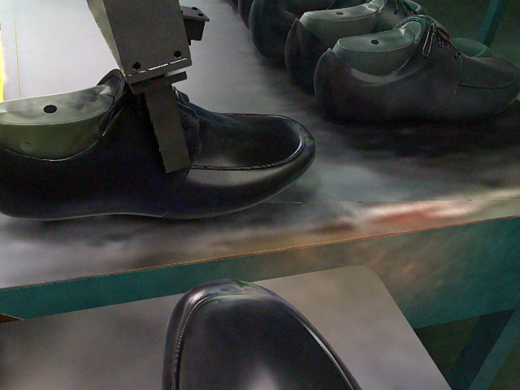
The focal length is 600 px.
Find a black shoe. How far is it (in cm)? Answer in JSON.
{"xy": [482, 87], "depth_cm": 70.8}
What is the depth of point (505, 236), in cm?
60.7
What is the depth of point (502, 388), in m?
1.274
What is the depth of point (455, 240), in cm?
58.3
